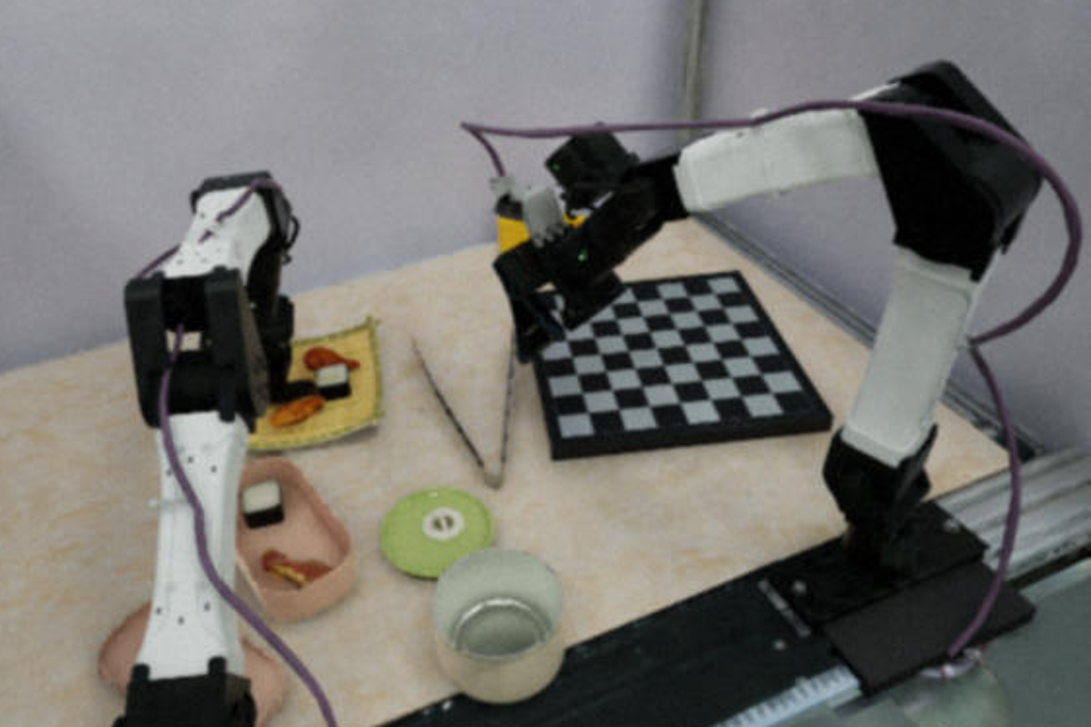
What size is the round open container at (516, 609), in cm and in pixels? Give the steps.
Physical size ≈ 13.0 cm
Edges: (494, 548), (500, 703)
Size in the image = √((500 − 494)² + (703 − 548)²) = 155 px
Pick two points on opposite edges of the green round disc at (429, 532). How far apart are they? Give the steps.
Physical size ≈ 11.7 cm
Edges: (387, 559), (481, 500)
Size in the image = √((481 − 387)² + (559 − 500)²) = 111 px
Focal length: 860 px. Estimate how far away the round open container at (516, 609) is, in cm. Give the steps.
Distance from the camera = focal length × physical size / size in the image = 860 × 13.0 / 155 = 72.1 cm
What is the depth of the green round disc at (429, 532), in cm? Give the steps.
Distance from the camera = focal length × physical size / size in the image = 860 × 11.7 / 111 = 90.6 cm
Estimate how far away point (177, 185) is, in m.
1.186
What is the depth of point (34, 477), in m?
1.012
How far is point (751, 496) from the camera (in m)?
0.904
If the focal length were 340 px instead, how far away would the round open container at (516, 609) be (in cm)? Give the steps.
Distance from the camera = focal length × physical size / size in the image = 340 × 13.0 / 155 = 28.5 cm
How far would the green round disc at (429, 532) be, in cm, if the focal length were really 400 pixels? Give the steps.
Distance from the camera = focal length × physical size / size in the image = 400 × 11.7 / 111 = 42.2 cm
